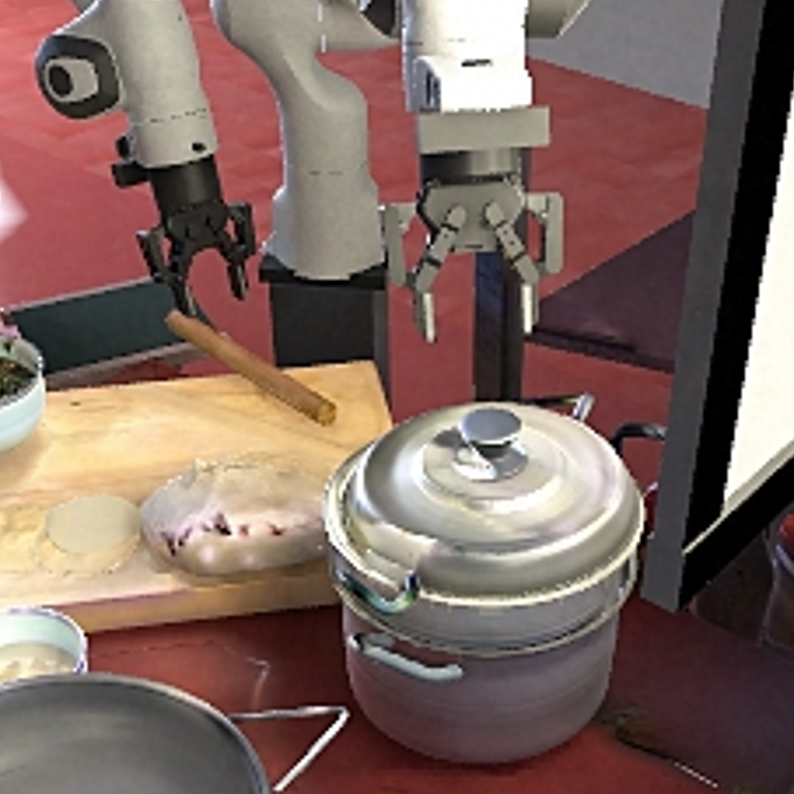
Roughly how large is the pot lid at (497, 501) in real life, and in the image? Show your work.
Actual span ≈ 23.7 cm
Opposite edges: (342, 501), (640, 501)
Span in pixels = 640 - 342 = 298 px
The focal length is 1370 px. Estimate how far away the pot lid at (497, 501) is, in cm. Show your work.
Depth = focal length * actual span / span in pixels = 1370 * 23.7 / 298 = 109.0 cm
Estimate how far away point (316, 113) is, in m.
1.696
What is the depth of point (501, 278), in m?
1.275
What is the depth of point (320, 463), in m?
1.447
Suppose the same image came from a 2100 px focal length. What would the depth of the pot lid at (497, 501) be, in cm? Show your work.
Depth = focal length * actual span / span in pixels = 2100 * 23.7 / 298 = 167.0 cm
